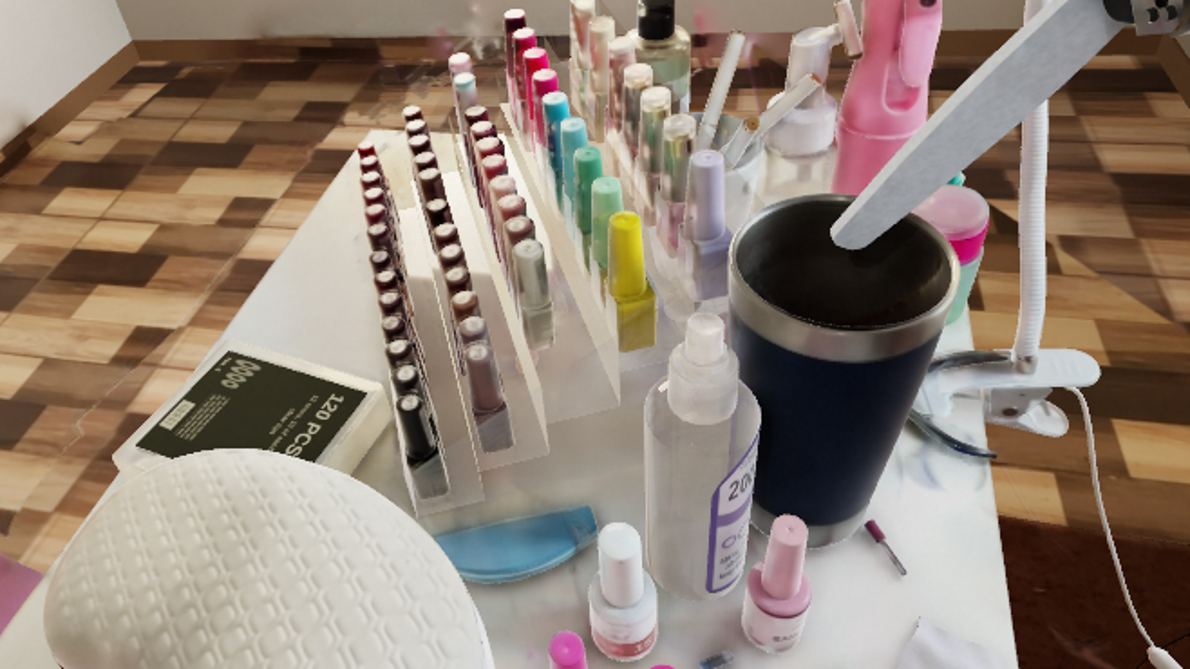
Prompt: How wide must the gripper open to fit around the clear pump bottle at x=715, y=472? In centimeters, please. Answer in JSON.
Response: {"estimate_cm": 4.7}

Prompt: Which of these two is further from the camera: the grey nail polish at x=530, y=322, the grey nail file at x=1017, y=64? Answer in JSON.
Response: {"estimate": "grey nail polish"}

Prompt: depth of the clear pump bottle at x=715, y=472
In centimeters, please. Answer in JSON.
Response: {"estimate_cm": 36.6}

